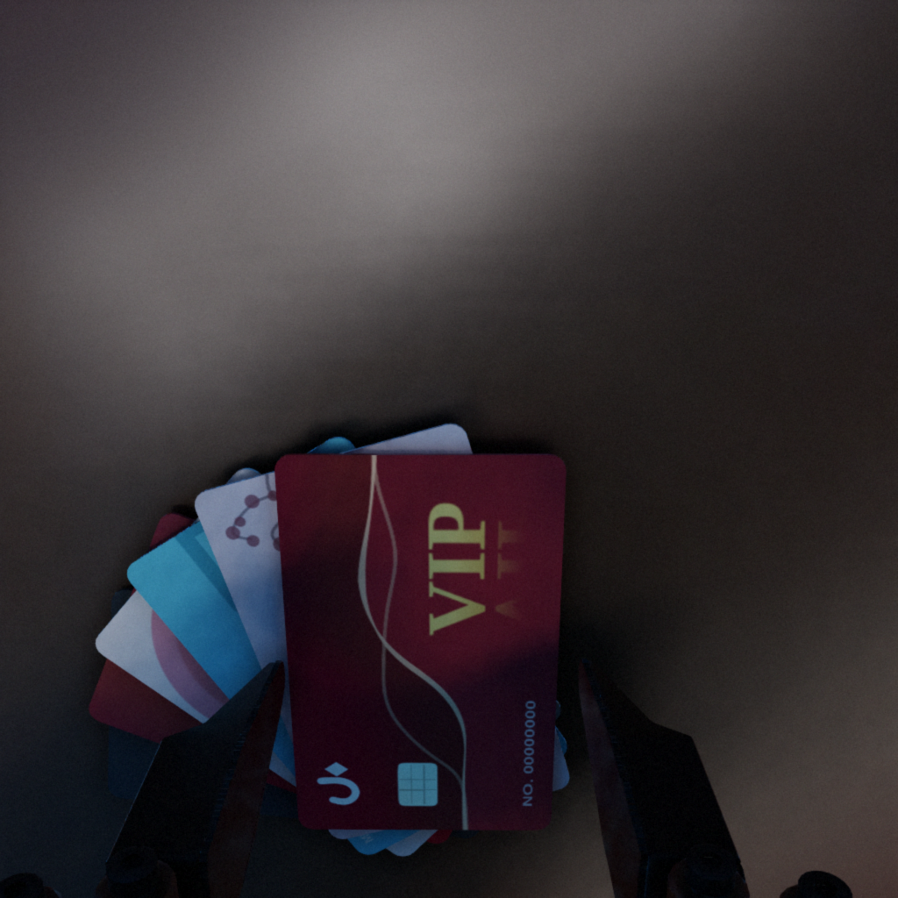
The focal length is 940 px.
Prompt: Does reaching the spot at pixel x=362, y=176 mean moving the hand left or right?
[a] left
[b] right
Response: [a] left

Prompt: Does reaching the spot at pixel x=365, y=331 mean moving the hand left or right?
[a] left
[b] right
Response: [a] left

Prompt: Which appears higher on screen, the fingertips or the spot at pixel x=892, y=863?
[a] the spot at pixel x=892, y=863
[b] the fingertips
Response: [b] the fingertips

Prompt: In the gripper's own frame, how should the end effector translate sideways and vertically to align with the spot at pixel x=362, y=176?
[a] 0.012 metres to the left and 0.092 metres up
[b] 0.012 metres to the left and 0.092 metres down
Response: [a] 0.012 metres to the left and 0.092 metres up

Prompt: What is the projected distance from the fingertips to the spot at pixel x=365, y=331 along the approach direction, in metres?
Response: 0.019 metres.

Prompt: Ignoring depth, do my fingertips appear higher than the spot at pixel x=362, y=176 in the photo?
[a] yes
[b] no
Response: [b] no

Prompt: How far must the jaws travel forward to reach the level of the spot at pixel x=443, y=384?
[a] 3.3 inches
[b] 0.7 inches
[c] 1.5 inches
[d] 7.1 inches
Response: [b] 0.7 inches

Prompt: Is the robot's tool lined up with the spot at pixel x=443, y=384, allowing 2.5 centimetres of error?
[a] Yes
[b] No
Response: [b] No

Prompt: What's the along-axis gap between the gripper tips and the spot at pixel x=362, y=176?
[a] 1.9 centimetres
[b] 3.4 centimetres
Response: [a] 1.9 centimetres

